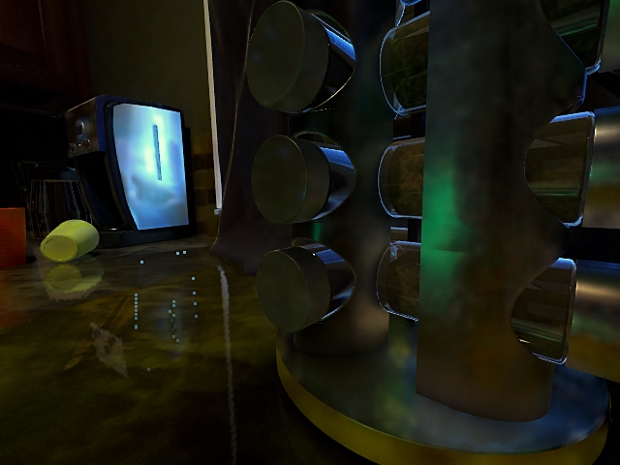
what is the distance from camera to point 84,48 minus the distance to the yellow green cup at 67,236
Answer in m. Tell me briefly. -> By about 0.568 metres.
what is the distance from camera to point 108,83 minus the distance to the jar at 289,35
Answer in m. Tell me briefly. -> By about 0.911 metres.
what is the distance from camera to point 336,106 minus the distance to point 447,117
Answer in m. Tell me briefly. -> By about 0.030 metres.
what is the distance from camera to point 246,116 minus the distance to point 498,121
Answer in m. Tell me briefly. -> By about 0.498 metres.
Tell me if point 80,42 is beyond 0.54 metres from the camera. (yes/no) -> Yes
